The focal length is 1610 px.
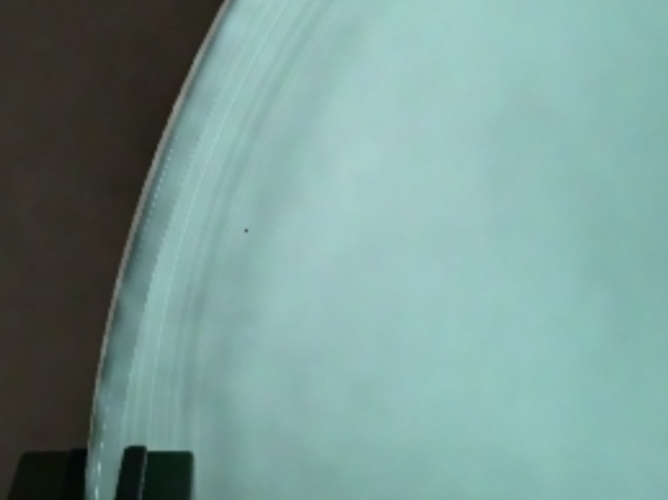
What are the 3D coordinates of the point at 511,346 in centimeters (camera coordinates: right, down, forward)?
(2.2, 1.2, 20.2)

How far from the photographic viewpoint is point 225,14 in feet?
0.453

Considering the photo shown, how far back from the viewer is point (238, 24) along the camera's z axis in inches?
5.44

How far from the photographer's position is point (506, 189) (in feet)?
0.643

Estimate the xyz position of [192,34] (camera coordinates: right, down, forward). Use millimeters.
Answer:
(-19, -29, 213)

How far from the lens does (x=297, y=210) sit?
17.9 centimetres

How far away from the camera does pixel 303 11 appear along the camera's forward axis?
0.171 meters

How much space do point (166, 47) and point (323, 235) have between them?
4.4cm

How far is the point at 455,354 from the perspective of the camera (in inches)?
7.77

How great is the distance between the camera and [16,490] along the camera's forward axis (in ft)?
0.490

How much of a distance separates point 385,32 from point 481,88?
0.016 meters

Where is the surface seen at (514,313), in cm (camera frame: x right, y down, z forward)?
(2.2, 0.8, 20.1)

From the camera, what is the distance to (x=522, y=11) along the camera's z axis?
7.52 inches

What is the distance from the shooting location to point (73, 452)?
6.10 inches

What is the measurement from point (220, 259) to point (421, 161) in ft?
0.094
